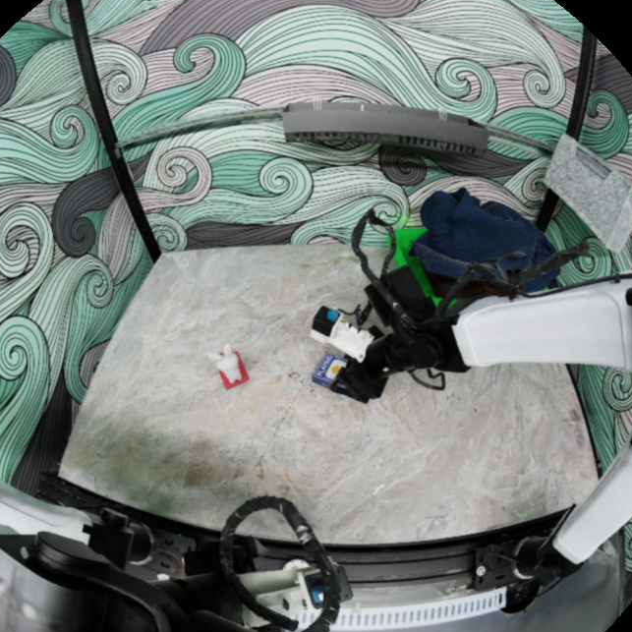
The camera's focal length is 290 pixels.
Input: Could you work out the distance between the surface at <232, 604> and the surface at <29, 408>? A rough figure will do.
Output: ~22 inches.
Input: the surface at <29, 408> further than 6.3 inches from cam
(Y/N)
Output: Y.
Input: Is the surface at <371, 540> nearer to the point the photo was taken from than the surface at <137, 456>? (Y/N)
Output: Y.
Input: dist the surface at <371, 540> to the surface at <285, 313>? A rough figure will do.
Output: ~18 inches.
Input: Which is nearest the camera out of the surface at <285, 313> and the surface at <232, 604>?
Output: The surface at <232, 604>.
